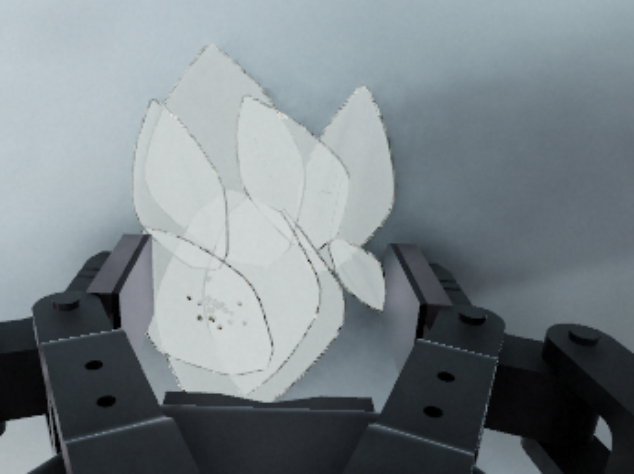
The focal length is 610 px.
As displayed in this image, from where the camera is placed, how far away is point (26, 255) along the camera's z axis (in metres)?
0.15

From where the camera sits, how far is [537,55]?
144 millimetres

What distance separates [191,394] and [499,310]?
0.336ft

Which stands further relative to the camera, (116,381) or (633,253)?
(633,253)

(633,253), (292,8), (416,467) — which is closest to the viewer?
(416,467)

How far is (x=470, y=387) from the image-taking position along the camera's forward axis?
8.5 cm

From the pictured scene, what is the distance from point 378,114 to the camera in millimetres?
142

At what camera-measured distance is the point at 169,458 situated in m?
0.06

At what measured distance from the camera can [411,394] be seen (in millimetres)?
82

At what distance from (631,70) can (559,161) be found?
0.03 metres

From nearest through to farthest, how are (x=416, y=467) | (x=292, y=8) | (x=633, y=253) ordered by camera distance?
(x=416, y=467)
(x=292, y=8)
(x=633, y=253)

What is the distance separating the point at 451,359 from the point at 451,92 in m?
0.08

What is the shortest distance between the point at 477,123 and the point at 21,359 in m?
0.11

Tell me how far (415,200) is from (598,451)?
69 mm

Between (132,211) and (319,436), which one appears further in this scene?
(132,211)

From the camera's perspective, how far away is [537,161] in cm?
15.3

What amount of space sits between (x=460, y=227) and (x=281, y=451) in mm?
94

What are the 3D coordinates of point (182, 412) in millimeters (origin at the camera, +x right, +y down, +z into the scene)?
(-19, 25, 84)

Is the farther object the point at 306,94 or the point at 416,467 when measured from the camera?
the point at 306,94

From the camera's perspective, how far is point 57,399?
7.5cm

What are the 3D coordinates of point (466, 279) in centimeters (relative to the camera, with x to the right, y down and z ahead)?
(3.9, 1.1, 16.3)

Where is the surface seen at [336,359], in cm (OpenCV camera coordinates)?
(0.5, 3.4, 17.0)

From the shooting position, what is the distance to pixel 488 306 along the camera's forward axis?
166mm
